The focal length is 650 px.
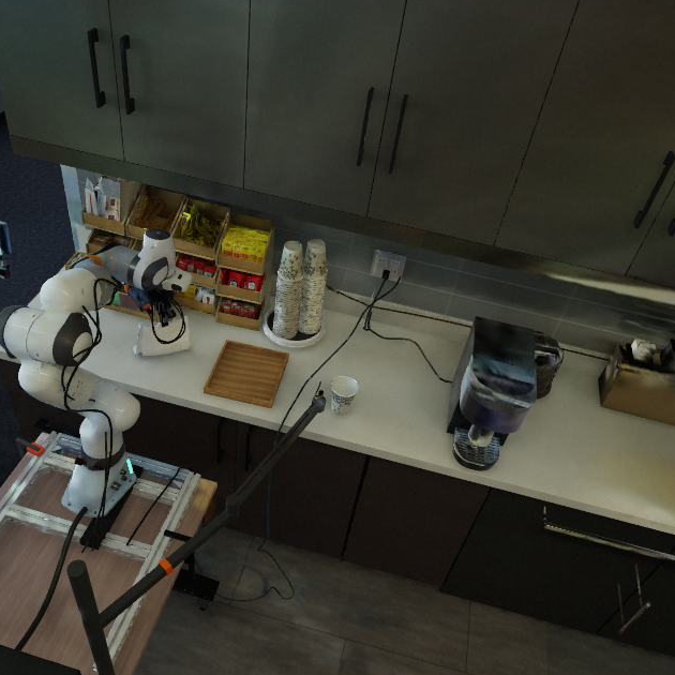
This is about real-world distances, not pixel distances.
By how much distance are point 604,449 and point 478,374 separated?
62.4 cm

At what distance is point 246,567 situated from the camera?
2636 mm

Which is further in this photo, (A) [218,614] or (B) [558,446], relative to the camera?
(A) [218,614]

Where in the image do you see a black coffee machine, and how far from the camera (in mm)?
(501, 372), 1913 mm

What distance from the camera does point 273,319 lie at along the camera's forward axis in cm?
239.9

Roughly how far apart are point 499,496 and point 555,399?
44.2 cm

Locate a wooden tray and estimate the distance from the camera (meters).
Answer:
(254,369), 2.231 meters

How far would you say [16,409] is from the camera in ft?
7.89

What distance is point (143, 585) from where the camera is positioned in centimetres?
145.4

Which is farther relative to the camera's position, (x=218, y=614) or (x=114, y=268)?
(x=218, y=614)

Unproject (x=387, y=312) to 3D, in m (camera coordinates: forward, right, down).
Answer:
(2.460, 0.190, -0.096)

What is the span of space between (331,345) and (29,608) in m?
1.23

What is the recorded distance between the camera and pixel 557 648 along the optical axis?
8.396ft

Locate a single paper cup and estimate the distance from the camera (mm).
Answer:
(343, 403), 2086 mm

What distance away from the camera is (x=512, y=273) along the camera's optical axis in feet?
7.36

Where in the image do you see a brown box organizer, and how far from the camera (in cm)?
(673, 402), 222.9 cm

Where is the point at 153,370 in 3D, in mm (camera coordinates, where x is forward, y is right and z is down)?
(2181, -619, 110)

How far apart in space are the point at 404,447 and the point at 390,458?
0.06 m

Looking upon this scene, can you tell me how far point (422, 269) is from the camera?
231.2 cm

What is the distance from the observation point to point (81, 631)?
168.6 centimetres

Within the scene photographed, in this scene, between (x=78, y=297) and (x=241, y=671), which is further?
(x=241, y=671)
